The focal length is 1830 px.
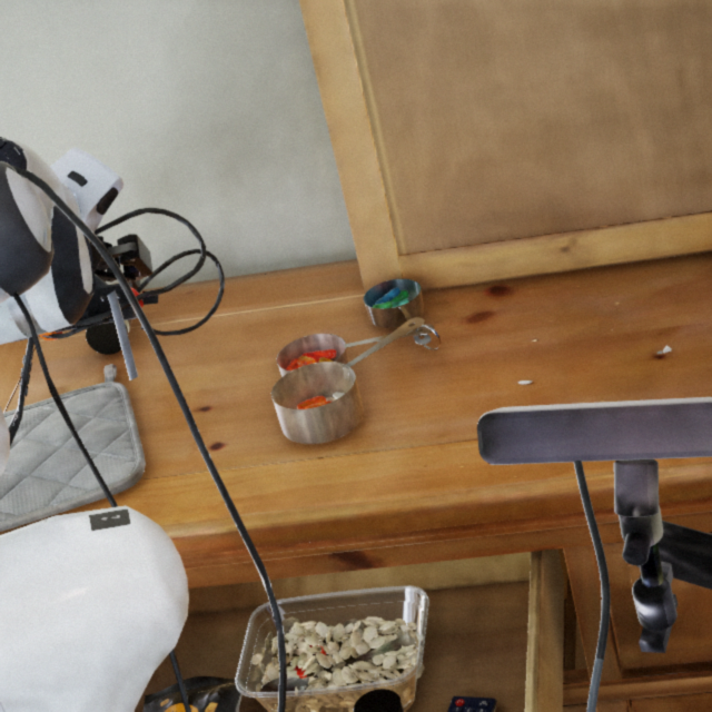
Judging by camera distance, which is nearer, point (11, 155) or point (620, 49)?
point (11, 155)

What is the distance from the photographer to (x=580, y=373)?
175.9 centimetres

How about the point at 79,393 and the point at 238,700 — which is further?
the point at 79,393

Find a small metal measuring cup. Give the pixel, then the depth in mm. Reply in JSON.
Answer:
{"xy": [388, 318], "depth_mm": 1903}

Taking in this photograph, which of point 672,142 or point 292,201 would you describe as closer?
point 672,142

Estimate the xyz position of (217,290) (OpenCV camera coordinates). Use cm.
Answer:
(-15.7, -7.4, 207.5)

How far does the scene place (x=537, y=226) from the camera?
75.43 inches

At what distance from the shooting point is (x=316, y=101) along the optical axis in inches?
79.01

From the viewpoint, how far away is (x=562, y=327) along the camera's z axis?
1.839m

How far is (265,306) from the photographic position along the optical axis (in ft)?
6.619

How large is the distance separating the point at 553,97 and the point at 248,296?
1.385 ft

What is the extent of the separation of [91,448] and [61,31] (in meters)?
0.484

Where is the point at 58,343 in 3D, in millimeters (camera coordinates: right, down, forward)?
(-334, -14, 2052)

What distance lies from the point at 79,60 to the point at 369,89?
1.145 ft

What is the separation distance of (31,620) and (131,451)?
73.7cm

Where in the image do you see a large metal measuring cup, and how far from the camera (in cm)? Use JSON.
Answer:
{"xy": [332, 373], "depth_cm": 180.3}

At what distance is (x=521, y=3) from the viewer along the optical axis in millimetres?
1816

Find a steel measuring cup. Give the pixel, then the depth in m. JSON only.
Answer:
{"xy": [324, 344], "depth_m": 1.874}

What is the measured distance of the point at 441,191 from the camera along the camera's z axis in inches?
75.40

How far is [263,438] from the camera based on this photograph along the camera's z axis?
1784mm
